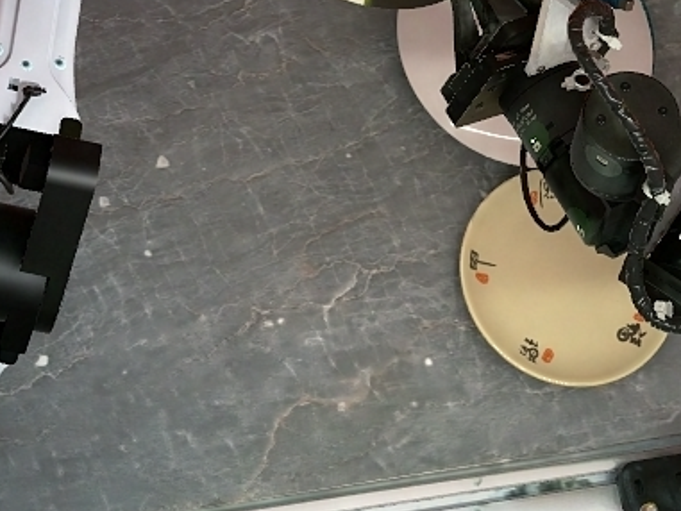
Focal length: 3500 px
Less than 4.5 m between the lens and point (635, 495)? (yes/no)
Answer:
yes
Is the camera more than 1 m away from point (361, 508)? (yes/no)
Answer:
yes
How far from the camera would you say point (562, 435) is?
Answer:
~2.29 m
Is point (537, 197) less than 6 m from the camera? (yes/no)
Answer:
yes
